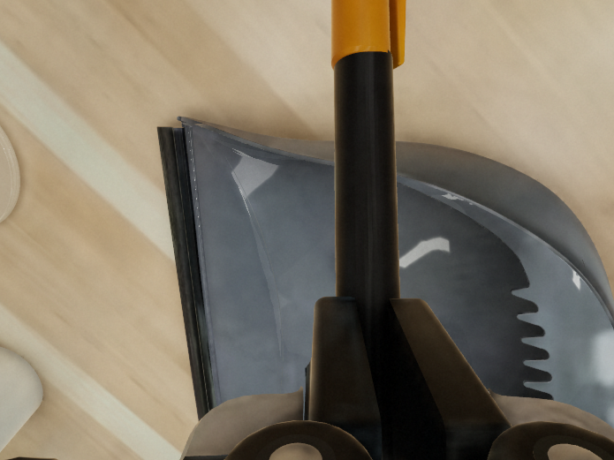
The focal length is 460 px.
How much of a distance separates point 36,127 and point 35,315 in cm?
11.5

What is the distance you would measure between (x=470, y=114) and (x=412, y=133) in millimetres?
26

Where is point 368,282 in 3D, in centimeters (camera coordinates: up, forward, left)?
(-0.9, 7.4, -1.0)

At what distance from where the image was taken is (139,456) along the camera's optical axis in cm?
30.4

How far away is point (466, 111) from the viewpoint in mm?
200

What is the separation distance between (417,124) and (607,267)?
0.371 feet

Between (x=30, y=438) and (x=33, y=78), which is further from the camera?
(x=30, y=438)

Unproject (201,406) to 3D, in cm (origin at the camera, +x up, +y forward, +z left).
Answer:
(-10.8, 27.6, 6.4)

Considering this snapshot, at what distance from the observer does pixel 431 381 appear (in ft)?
0.158

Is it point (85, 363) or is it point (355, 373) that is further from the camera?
point (85, 363)

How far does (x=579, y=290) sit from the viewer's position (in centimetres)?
14.3

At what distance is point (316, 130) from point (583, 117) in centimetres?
11.5

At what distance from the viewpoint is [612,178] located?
19.8cm

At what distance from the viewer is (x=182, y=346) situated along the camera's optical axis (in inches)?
10.56

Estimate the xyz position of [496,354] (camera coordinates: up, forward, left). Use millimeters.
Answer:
(-64, 230, -98)

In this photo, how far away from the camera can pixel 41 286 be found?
0.272 metres

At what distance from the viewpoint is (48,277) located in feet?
0.882

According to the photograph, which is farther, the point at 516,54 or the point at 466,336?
the point at 466,336

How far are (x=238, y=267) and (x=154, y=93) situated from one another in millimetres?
94

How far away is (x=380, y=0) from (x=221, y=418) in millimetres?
76

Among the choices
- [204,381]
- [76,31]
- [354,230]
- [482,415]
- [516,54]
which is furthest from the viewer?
[204,381]

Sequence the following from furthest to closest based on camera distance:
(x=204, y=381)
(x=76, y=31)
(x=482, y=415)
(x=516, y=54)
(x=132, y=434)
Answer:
(x=132, y=434), (x=204, y=381), (x=76, y=31), (x=516, y=54), (x=482, y=415)

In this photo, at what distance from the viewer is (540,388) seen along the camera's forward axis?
0.507 feet
